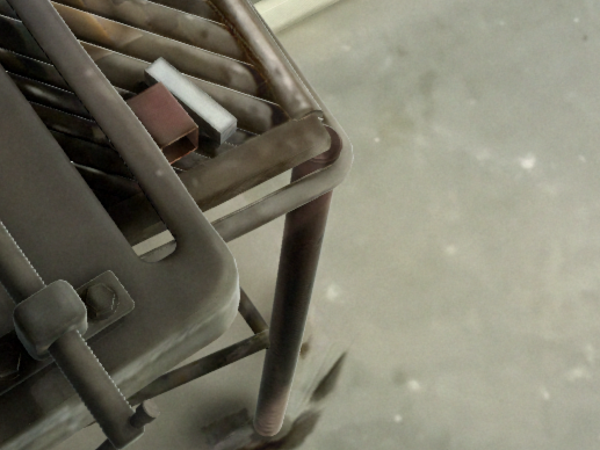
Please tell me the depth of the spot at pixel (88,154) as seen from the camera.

67.0 cm

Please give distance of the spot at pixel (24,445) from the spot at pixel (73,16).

27.2 cm

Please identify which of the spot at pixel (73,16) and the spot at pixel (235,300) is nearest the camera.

the spot at pixel (235,300)

